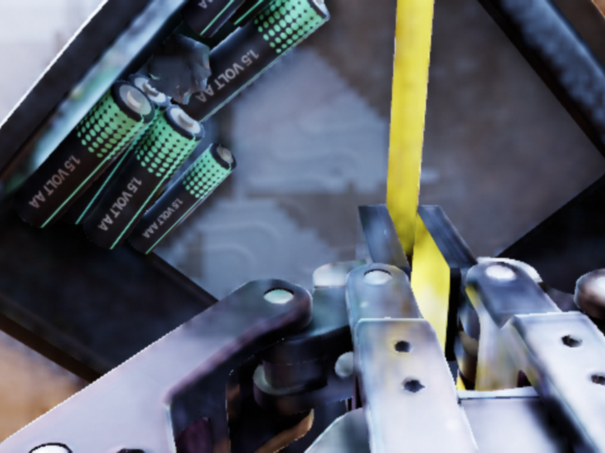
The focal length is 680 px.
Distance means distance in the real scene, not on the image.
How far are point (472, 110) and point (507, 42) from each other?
2.4 cm

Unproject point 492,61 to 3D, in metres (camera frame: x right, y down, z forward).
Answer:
(0.059, -0.052, 0.210)

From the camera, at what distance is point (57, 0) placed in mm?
192

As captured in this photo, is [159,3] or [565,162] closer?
[159,3]

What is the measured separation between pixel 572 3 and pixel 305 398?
0.357ft

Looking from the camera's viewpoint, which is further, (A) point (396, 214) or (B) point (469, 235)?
(B) point (469, 235)

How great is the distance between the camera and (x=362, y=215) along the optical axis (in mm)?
156

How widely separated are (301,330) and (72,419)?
0.138 ft

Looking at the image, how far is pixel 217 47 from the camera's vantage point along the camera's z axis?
0.197 metres

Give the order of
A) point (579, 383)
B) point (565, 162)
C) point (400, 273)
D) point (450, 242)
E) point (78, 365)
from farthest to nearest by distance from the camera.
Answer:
point (565, 162) → point (78, 365) → point (450, 242) → point (400, 273) → point (579, 383)

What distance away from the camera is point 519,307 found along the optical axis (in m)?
0.111

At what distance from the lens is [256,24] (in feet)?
0.624

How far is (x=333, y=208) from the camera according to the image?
0.236m

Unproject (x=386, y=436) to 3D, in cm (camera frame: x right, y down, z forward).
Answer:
(0.9, 2.4, 7.7)

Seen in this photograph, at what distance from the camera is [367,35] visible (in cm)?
20.5

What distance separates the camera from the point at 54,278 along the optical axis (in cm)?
21.2

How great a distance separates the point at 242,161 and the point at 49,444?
150mm
